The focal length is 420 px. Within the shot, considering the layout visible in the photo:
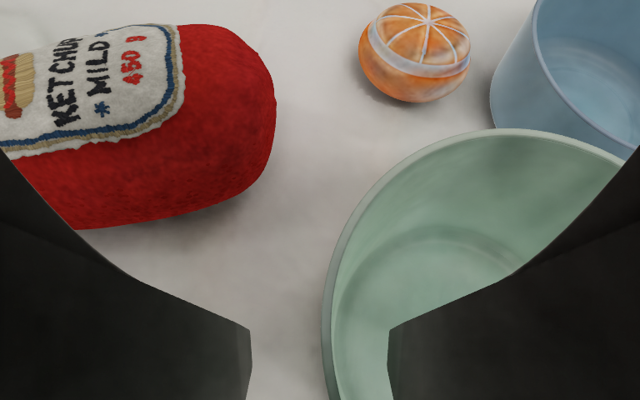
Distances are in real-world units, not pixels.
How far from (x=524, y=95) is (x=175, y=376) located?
198 mm

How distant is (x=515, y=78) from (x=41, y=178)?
0.679 ft

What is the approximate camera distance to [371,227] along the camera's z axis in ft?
0.51

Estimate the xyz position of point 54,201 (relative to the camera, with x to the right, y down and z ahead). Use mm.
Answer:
(-96, 0, 151)

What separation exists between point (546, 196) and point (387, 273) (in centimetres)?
7.6

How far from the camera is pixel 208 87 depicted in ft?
0.49

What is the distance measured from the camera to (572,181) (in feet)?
0.48

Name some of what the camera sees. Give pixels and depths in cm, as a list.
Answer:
- halved orange toy [423,72]: 20.3 cm

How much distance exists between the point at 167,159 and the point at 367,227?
0.249 ft

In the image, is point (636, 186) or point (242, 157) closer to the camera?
point (636, 186)

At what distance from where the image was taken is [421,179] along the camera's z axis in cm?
14.6

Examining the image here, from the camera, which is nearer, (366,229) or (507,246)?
(366,229)

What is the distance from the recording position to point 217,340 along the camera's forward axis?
7.3 cm

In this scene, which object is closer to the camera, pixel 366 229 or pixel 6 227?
pixel 6 227

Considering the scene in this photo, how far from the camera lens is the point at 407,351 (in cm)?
8.3

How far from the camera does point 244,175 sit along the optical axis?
0.559ft

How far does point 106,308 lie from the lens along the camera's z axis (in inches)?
1.50

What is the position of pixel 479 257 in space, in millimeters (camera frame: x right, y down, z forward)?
(78, 28, 203)
